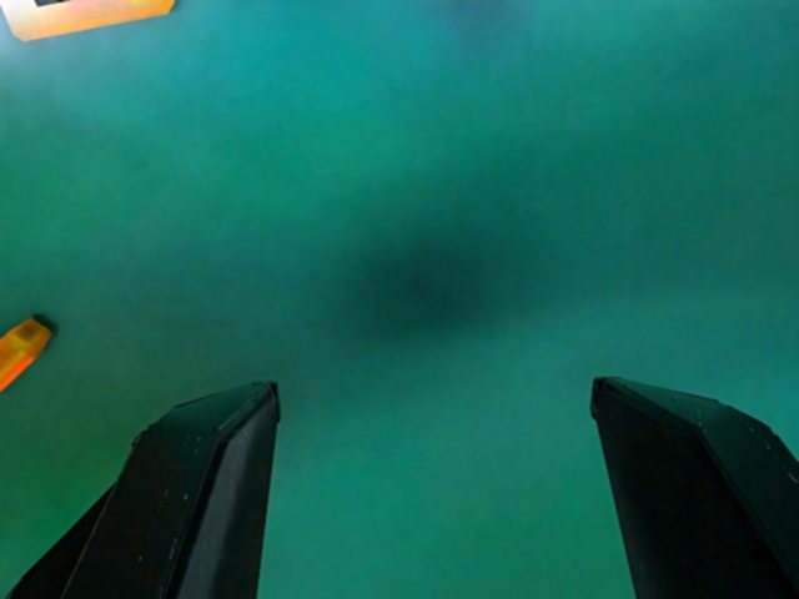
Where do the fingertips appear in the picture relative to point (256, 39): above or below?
In the picture, the fingertips are below point (256, 39).
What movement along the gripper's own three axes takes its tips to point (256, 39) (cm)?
Shift 2.4 centimetres to the left, 4.3 centimetres up and 2.0 centimetres forward.
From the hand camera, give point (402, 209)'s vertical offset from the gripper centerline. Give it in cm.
Target offset 1.8 centimetres up.
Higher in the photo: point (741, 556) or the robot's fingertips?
In the photo, the robot's fingertips appear higher than point (741, 556).
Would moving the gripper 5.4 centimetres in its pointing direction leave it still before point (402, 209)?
no
